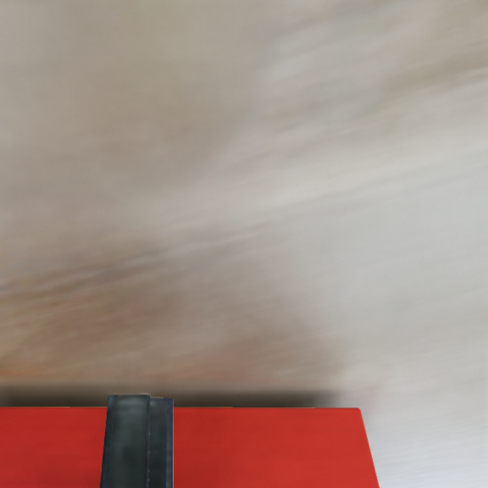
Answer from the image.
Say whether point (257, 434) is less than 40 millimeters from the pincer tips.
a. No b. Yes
a
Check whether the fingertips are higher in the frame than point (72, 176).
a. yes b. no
b
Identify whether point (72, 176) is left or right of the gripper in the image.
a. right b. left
b
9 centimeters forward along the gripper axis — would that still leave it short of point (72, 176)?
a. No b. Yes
a
